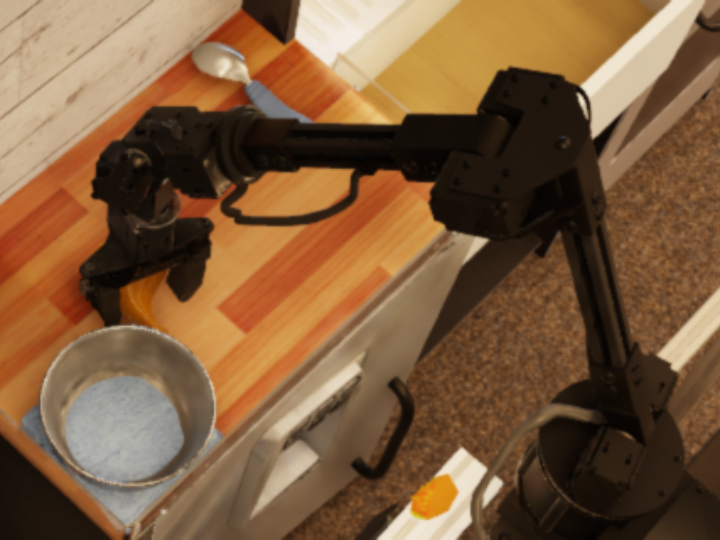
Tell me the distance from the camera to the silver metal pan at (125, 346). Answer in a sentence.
The distance between the camera and the silver metal pan at (125, 346) comes out to 1.33 m.
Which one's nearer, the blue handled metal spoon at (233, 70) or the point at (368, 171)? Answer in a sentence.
Between the blue handled metal spoon at (233, 70) and the point at (368, 171), the lens is nearest to the point at (368, 171).
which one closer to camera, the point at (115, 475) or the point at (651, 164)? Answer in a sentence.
Depth-wise, of the point at (115, 475) and the point at (651, 164), the nearer is the point at (115, 475).
